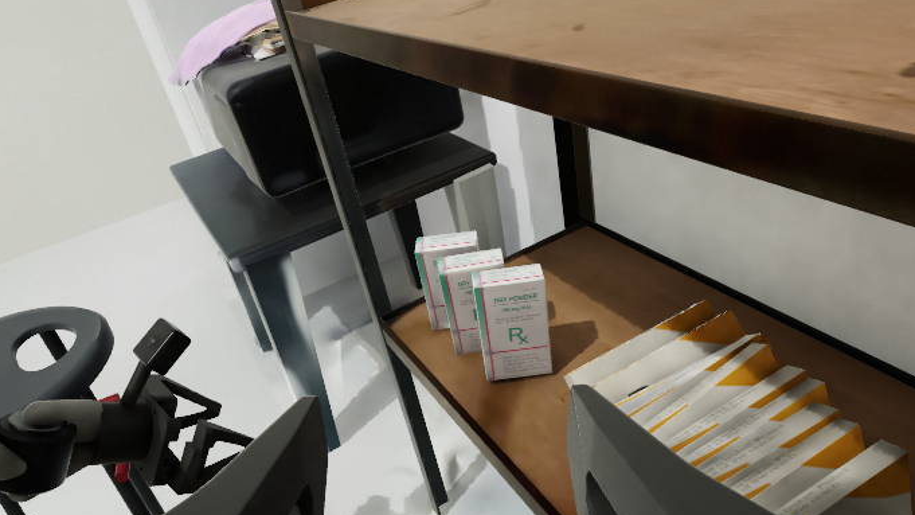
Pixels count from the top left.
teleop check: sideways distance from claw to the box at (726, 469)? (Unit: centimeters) Right 19.2 cm
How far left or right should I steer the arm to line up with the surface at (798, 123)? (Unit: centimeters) Right 10.6 cm
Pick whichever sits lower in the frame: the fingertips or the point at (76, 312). The fingertips
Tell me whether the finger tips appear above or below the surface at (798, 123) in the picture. Below
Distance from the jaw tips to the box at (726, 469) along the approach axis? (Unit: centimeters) 21.9 cm
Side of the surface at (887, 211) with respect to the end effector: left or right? Right
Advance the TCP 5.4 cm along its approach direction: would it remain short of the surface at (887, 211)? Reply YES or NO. YES
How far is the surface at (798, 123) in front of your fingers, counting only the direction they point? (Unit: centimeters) 9.9 cm
